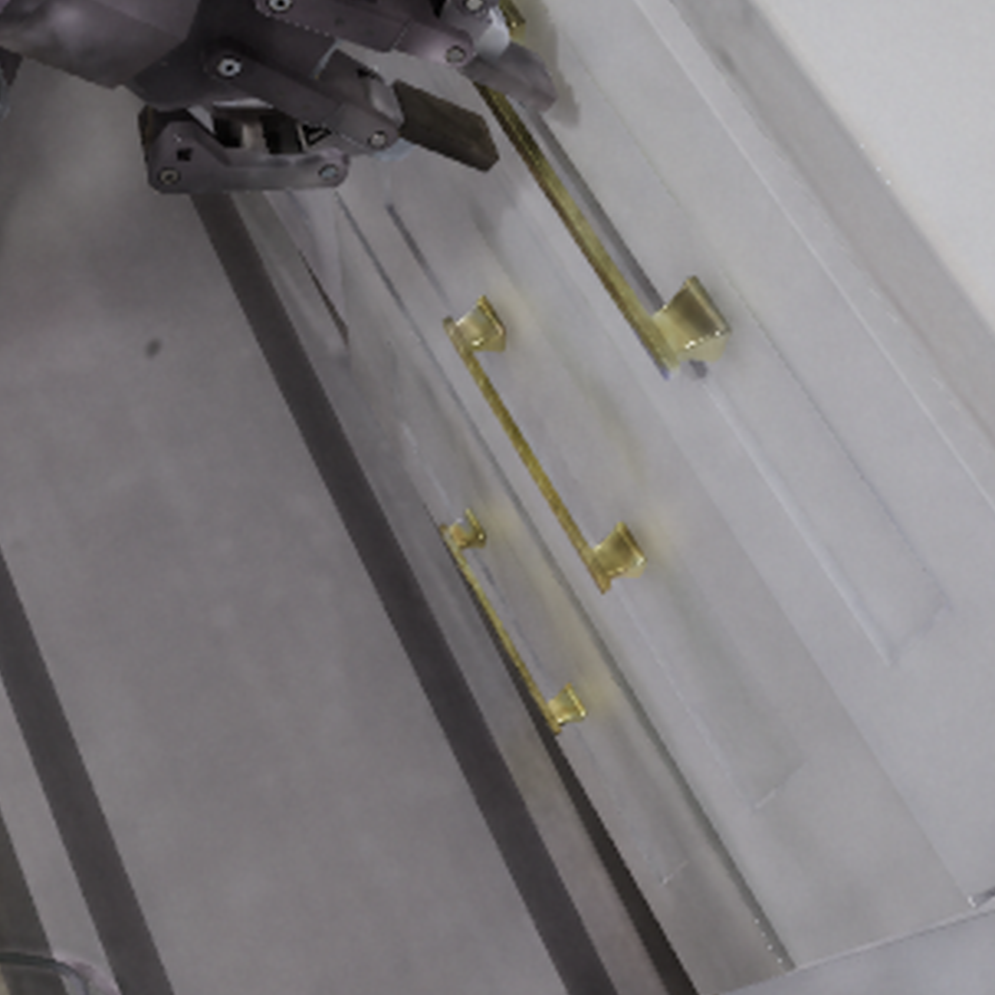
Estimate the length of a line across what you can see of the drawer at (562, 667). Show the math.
Real span: about 52.0 cm
Edge pixels: (341, 293), (750, 984)
Span in pixels = sqrt((750 - 341)^2 + (984 - 293)^2) = 803 px
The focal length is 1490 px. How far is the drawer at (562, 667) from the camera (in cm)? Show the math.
Depth = focal length * real span / span in pixels = 1490 * 52.0 / 803 = 96.5 cm
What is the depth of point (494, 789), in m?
1.151
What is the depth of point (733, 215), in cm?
42.2
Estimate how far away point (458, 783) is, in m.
1.149
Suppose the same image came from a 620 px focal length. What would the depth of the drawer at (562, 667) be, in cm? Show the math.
Depth = focal length * real span / span in pixels = 620 * 52.0 / 803 = 40.1 cm
